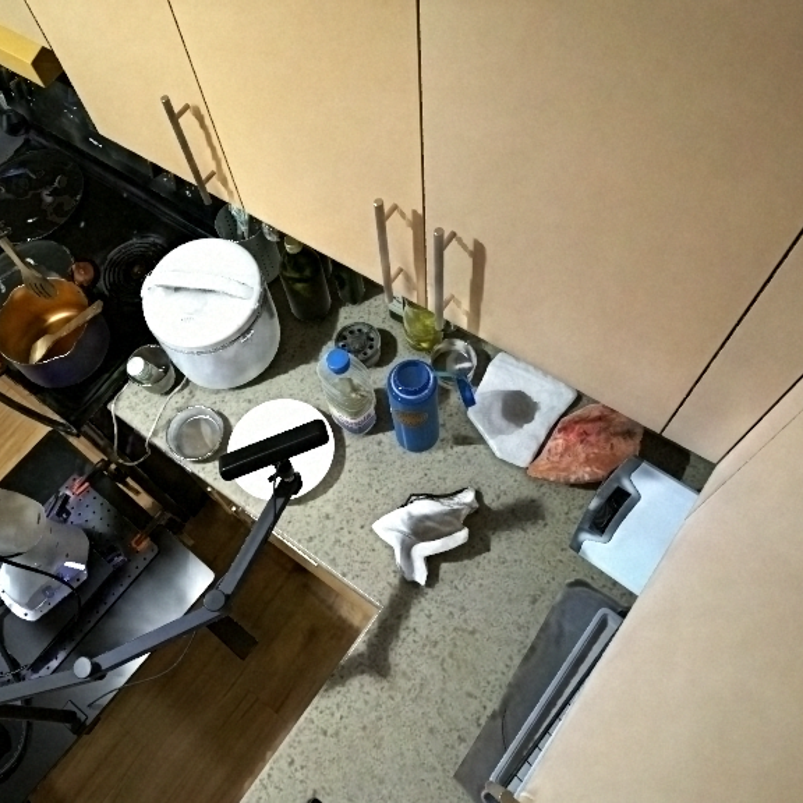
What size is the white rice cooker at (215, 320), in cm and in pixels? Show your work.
Actual size ≈ 32.6 cm
Opposite edges: (179, 247), (246, 381)
Size in the image = √((246 − 179)² + (381 − 247)²) = 150 px
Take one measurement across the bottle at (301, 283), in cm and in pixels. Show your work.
Actual size ≈ 9.0 cm
Opposite edges: (285, 289), (324, 277)
Size in the image = √((324 − 285)² + (289 − 277)²) = 41 px
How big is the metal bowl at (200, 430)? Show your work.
Actual size ≈ 12.6 cm
Opposite edges: (166, 432), (222, 432)
Size in the image = 222 − 166 = 56 px
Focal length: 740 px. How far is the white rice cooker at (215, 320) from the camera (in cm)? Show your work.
Distance from the camera = focal length × actual size ÷ size in the image = 740 × 32.6 ÷ 150 = 160.8 cm
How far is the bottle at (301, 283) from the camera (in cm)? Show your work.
Distance from the camera = focal length × actual size ÷ size in the image = 740 × 9.0 ÷ 41 = 162.4 cm
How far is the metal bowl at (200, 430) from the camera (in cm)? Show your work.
Distance from the camera = focal length × actual size ÷ size in the image = 740 × 12.6 ÷ 56 = 166.5 cm
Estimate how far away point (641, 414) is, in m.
0.90
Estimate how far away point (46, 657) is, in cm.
161.9
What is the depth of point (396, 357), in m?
1.67
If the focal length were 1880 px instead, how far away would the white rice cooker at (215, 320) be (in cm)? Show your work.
Distance from the camera = focal length × actual size ÷ size in the image = 1880 × 32.6 ÷ 150 = 408.6 cm
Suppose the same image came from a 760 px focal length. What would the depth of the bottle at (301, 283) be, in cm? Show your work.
Distance from the camera = focal length × actual size ÷ size in the image = 760 × 9.0 ÷ 41 = 166.8 cm
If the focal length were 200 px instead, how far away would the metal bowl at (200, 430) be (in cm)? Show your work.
Distance from the camera = focal length × actual size ÷ size in the image = 200 × 12.6 ÷ 56 = 45.0 cm
